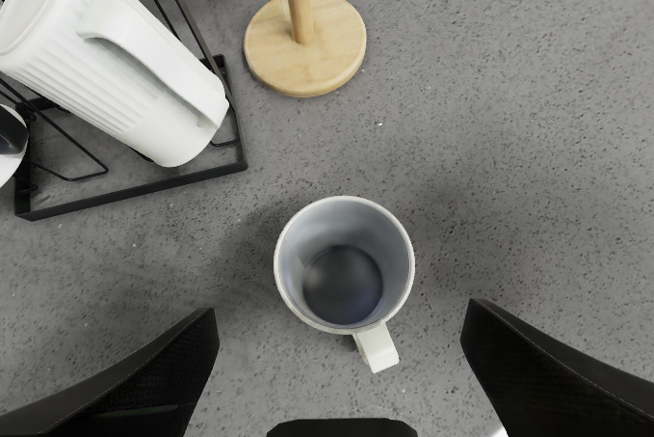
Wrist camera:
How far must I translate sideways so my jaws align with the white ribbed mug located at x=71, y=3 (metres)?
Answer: For the white ribbed mug located at x=71, y=3: 0.12 m to the left.
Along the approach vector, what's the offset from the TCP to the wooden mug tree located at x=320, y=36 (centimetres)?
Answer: 28 cm.
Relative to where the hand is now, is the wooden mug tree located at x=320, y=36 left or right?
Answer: My answer: left.
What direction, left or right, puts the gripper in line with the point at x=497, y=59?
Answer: For the point at x=497, y=59, it's right.
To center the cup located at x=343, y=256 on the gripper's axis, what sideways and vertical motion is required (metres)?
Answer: To line the gripper up with the cup located at x=343, y=256 in its own frame, it should move 0.01 m to the right and 0.04 m down.
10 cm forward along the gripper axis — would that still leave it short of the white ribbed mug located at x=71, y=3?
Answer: No.
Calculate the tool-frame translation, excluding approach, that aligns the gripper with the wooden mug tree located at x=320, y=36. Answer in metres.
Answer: The sideways and vertical offset from the gripper's axis to the wooden mug tree located at x=320, y=36 is 0.02 m to the left and 0.15 m up.
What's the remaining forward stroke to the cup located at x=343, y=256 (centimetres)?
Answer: Around 14 cm forward.
